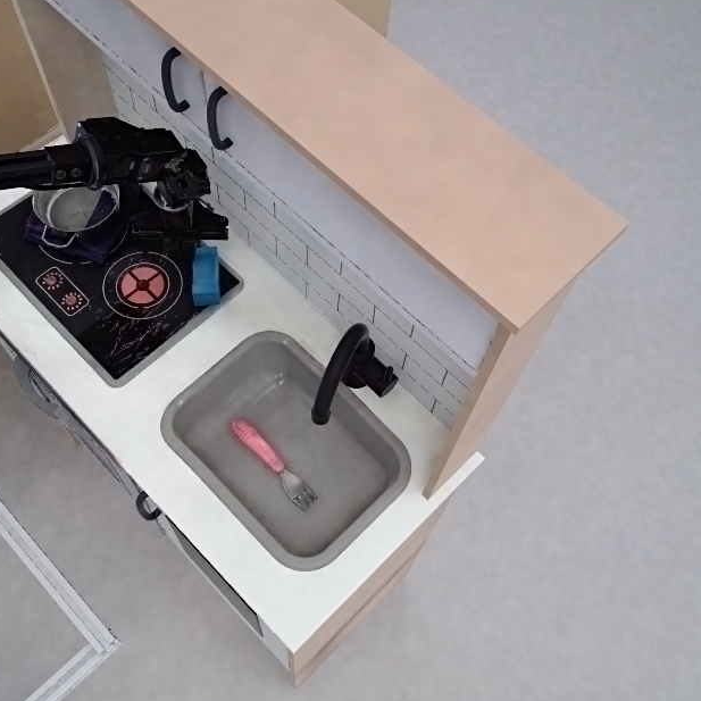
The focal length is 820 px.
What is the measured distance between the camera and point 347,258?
0.64 meters

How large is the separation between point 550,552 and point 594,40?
1349mm

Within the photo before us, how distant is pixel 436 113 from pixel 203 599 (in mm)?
1147

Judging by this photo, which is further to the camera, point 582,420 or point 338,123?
point 582,420

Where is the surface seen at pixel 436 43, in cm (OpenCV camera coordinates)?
(22.0, -78.2, 209.1)

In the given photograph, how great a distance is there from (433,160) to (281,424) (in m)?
0.51

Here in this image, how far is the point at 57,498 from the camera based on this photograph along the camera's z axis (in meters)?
1.52

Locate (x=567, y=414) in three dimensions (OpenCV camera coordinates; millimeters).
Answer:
(437, 128, 1653)

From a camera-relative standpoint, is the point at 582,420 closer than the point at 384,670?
No

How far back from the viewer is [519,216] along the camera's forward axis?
1.617ft

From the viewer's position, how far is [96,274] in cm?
95.1

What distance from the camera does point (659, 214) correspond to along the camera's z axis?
1.89m

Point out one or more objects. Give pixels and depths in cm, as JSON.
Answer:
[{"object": "fork", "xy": [267, 453], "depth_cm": 92.2}, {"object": "silver metal pot", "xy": [59, 207], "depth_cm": 97.3}]

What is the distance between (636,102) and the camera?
6.687ft

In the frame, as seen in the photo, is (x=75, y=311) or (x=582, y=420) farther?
(x=582, y=420)

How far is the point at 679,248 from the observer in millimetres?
1849

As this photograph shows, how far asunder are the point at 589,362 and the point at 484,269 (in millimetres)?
1304

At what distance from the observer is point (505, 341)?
20.89 inches
